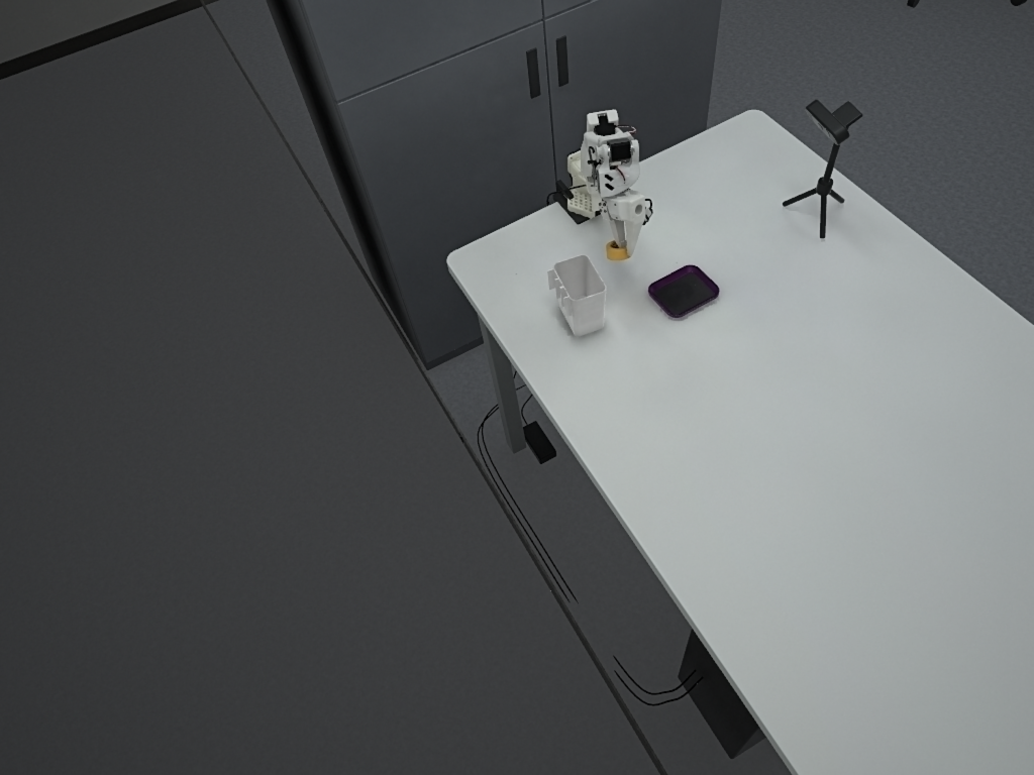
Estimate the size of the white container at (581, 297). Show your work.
Physical size ≈ 13.3 cm
Opposite edges: (563, 260), (600, 328)
Apparent size = √((600 − 563)² + (328 − 260)²) = 77 px
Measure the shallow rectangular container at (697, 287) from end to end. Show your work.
Physical size ≈ 10.6 cm
Opposite edges: (658, 304), (708, 277)
Apparent size = √((708 − 658)² + (304 − 277)²) = 57 px
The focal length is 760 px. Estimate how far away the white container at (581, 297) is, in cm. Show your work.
Depth = focal length × physical size ÷ apparent size = 760 × 13.3 ÷ 77 = 131.3 cm
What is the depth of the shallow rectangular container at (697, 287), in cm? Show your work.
Depth = focal length × physical size ÷ apparent size = 760 × 10.6 ÷ 57 = 141.3 cm
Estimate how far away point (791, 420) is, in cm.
118.0
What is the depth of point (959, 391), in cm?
117.8
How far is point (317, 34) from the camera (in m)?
1.320
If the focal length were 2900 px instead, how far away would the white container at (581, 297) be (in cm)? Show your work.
Depth = focal length × physical size ÷ apparent size = 2900 × 13.3 ÷ 77 = 500.9 cm
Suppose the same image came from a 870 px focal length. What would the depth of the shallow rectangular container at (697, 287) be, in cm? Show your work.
Depth = focal length × physical size ÷ apparent size = 870 × 10.6 ÷ 57 = 161.8 cm
